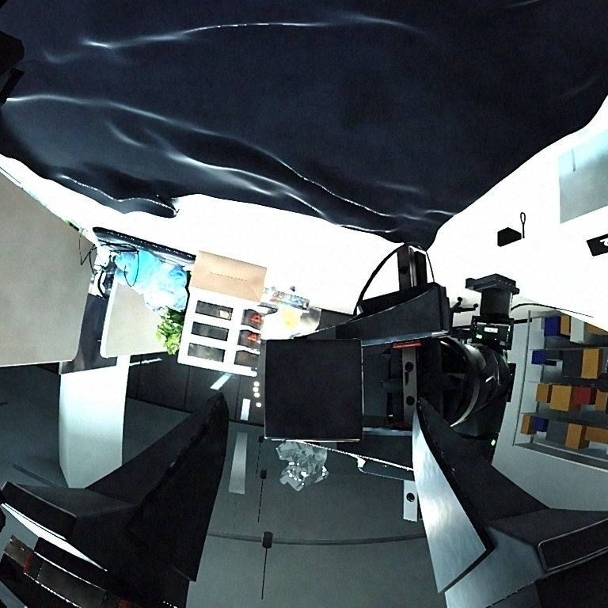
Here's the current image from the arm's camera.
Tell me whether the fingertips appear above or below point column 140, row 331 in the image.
Below.
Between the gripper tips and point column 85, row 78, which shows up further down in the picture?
The gripper tips.
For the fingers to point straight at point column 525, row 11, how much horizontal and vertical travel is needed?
4.0 inches to the right; 6.8 inches up.
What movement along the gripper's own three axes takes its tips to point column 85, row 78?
8.4 inches to the left; 7.3 inches up; 5.5 inches forward.
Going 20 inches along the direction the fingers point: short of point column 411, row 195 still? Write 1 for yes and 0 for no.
0
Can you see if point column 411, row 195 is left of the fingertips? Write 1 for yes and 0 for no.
0
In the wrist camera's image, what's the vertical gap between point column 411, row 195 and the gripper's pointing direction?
1.7 inches up.
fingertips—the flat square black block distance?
About 0.3 inches.
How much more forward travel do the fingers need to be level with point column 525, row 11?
About 2.7 inches.
